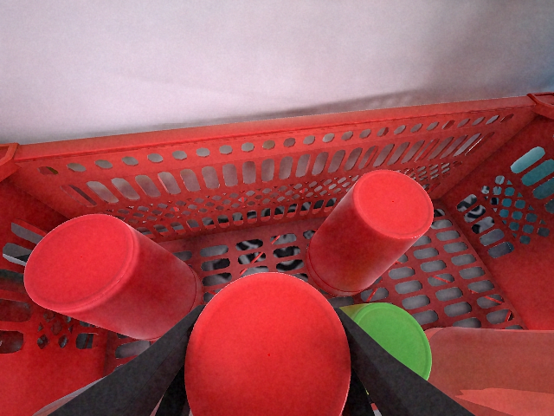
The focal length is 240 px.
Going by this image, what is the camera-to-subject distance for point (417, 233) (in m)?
0.148

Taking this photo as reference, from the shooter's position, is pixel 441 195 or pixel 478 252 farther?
pixel 441 195

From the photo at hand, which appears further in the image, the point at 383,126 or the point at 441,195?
the point at 441,195

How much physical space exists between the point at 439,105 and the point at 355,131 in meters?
0.073

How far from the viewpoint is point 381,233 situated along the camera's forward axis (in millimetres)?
147

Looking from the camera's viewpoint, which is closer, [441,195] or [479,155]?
[479,155]

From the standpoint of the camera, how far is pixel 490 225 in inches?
12.21

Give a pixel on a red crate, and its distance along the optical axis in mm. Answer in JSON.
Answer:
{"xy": [28, 205], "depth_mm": 165}

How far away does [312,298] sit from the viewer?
83 mm

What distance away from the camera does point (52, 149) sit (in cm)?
14.7

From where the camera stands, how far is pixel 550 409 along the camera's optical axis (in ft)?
0.397

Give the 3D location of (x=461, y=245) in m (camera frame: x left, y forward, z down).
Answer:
(-0.223, 0.294, 0.045)

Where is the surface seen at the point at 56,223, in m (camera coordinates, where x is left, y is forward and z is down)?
(0.168, 0.186, 0.012)

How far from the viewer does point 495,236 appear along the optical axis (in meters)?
0.303

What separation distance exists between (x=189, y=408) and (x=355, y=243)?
128mm

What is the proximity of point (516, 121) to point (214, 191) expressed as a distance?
0.272 m

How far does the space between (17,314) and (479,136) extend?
39.2 cm

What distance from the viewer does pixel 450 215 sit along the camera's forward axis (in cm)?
30.8
